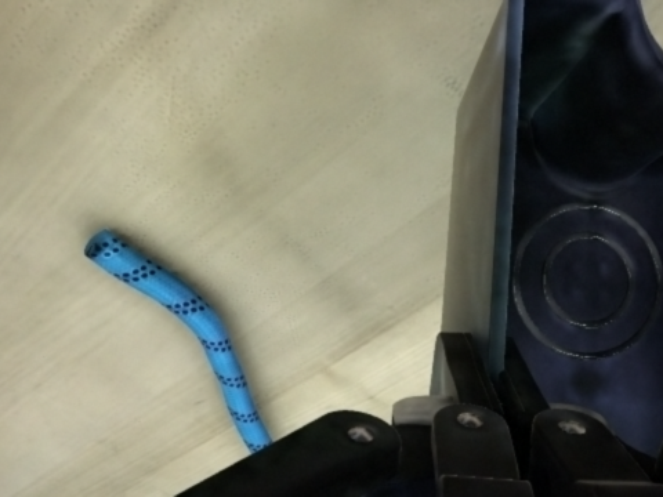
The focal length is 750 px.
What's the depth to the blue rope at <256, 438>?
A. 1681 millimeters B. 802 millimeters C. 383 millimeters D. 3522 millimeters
C
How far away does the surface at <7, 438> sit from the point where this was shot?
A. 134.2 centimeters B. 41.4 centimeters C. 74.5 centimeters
B
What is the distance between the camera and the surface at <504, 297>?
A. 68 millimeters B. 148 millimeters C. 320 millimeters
B
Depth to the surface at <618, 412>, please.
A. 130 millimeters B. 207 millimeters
B
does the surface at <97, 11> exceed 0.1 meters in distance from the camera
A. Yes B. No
A
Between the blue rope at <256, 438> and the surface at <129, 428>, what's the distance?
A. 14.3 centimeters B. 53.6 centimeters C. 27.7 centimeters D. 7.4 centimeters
D
